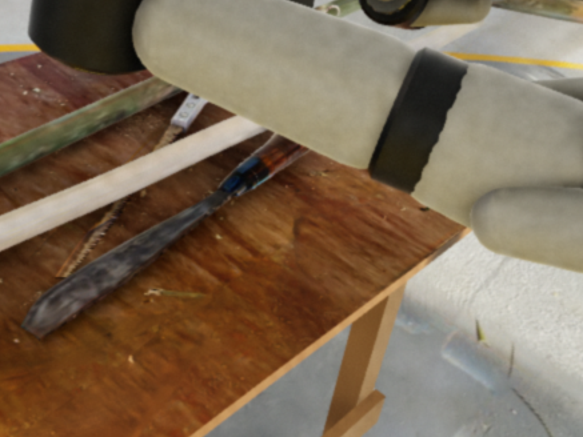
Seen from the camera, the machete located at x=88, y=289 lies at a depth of fifty-seven centimetres.
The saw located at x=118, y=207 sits sixty-six centimetres from the camera.
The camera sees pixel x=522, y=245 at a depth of thirty-one centimetres.
